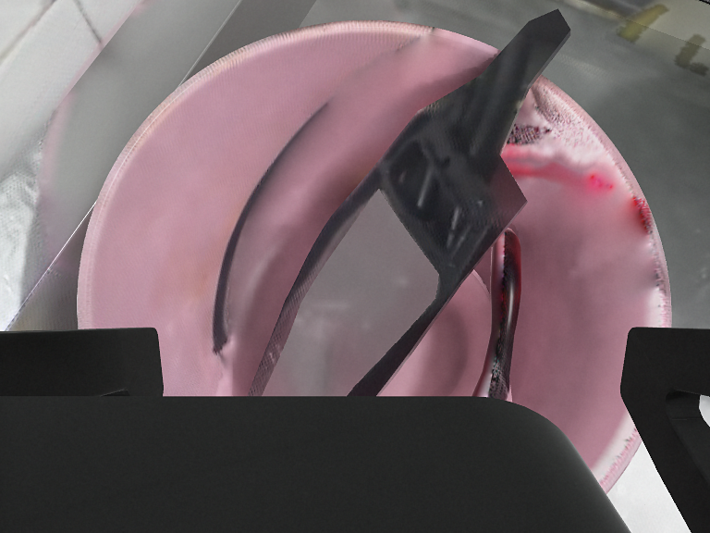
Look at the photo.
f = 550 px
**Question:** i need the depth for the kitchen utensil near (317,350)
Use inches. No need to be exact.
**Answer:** 13 inches

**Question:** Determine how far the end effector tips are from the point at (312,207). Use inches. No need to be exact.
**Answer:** 12 inches

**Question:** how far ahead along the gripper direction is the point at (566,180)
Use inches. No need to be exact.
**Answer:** 8 inches

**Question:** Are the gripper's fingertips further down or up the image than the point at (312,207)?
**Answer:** down

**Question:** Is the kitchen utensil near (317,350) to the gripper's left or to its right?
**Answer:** left

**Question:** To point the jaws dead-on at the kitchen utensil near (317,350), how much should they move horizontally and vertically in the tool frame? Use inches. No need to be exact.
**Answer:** left: 1 inch, down: 4 inches

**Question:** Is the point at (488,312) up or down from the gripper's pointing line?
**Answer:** down

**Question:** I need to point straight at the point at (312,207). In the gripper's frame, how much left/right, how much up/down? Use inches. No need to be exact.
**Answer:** left: 2 inches and down: 1 inch

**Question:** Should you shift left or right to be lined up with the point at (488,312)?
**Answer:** right

